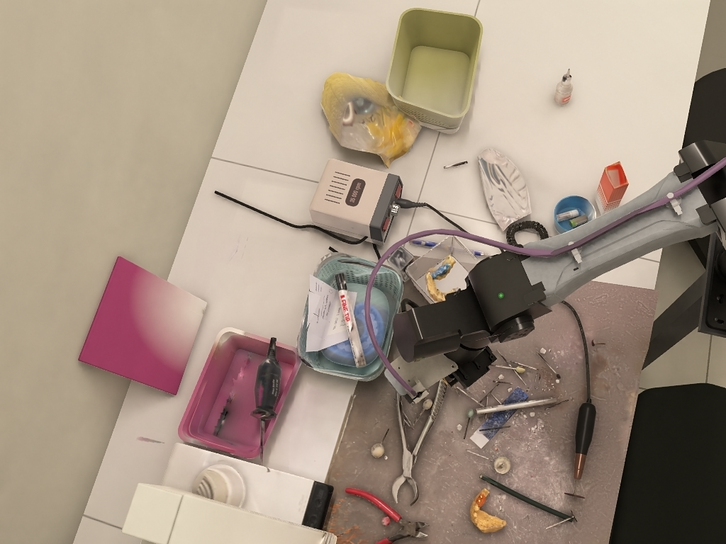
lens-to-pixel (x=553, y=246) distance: 72cm
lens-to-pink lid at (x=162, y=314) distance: 105cm
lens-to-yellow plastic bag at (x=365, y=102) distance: 114cm
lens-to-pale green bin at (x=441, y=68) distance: 122cm
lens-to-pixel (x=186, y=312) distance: 109cm
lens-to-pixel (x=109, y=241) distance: 96cm
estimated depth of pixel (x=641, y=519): 116cm
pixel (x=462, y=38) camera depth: 120cm
